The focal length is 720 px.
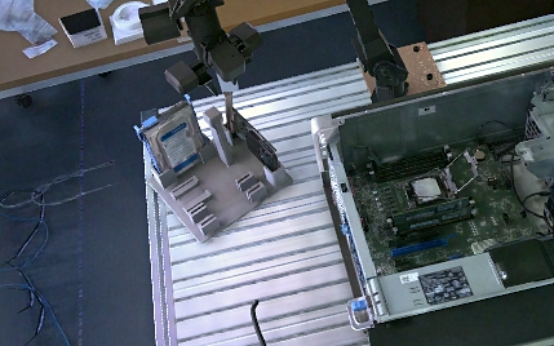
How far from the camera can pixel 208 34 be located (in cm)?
124.0

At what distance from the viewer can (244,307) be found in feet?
4.042

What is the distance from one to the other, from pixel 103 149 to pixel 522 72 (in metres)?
1.856

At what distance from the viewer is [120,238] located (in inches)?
96.37

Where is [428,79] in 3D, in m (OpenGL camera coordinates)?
(0.313, 0.194, -1.484)

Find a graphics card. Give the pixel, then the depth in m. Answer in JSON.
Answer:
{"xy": [266, 152], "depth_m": 1.367}

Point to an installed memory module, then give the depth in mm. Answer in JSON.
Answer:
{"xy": [452, 216], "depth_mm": 1229}

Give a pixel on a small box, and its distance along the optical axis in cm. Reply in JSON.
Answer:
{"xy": [91, 22], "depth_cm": 191.6}

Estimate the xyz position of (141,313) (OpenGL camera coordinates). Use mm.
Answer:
(-425, -439, -2241)

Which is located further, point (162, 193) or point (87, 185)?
point (87, 185)

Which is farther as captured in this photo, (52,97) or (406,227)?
(52,97)

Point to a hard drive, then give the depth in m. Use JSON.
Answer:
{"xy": [169, 150], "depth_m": 1.384}

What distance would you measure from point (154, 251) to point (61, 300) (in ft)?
3.674

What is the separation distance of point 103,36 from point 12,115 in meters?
1.230

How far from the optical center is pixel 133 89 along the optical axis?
2.939m

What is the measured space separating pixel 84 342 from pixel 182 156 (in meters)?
1.049

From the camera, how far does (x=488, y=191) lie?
1273 millimetres

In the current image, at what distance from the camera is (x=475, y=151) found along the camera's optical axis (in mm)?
1329

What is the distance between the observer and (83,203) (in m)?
2.580

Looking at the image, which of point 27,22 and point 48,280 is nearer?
point 27,22

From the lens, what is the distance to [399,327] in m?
0.998

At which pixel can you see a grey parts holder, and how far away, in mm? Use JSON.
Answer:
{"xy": [240, 187], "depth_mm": 1377}
